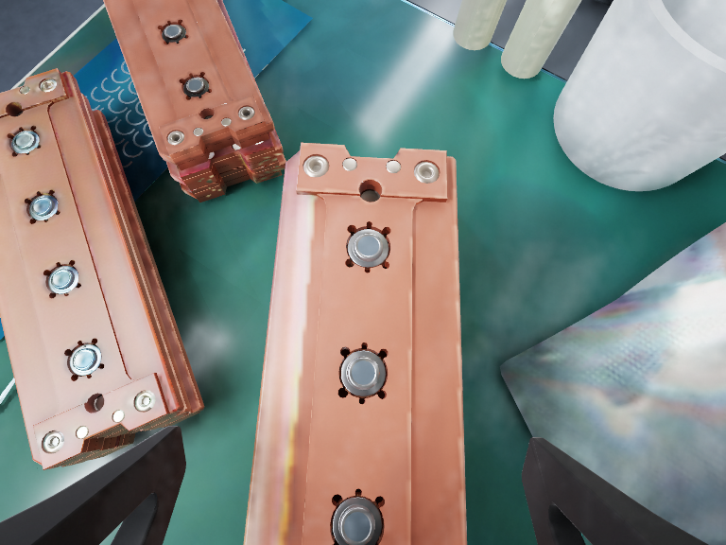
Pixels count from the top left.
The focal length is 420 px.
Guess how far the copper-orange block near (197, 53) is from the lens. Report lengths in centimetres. 23.2 cm
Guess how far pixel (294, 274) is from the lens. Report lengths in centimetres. 13.4 cm
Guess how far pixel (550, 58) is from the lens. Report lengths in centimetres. 29.7 cm
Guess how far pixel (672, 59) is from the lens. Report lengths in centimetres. 18.3 cm
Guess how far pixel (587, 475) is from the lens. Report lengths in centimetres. 8.4 cm
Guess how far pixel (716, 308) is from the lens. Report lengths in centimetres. 20.4 cm
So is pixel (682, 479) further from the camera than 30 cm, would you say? no
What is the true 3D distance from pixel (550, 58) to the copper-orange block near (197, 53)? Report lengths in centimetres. 23.6 cm
